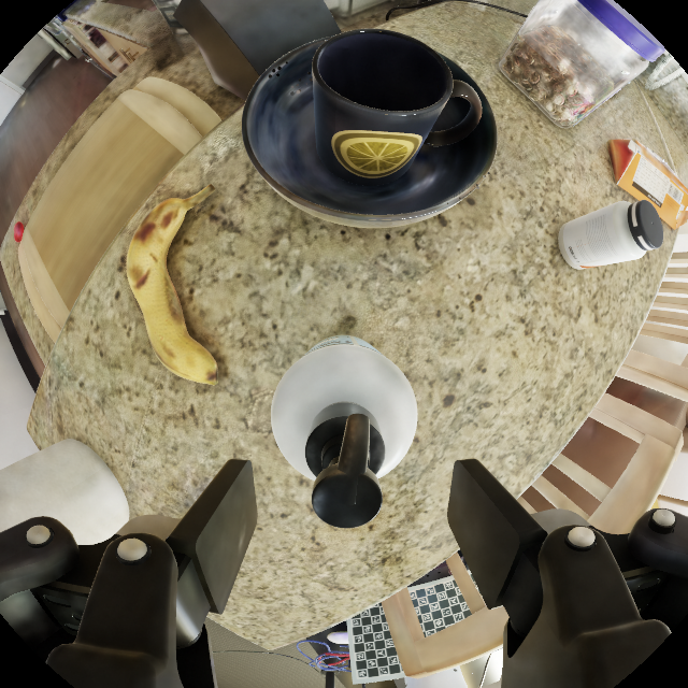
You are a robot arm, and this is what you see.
Q: From this vantage point, how far off is the white pill bottle near (x=599, y=232)?
A: 6.9 inches
Q: depth check: the clear jar near (x=552, y=80) beyond the orange package near (x=626, y=157)? (yes/no)
A: no
Q: Give me the range from the camera to the dark navy mug near (x=398, y=94).
A: 7.0 inches
Q: What's the range from the camera to the point at (x=341, y=435)?
A: 3.7 inches
Q: Tell me how far into the scene the point at (x=332, y=321) sits, measured from the camera.
A: 9.5 inches
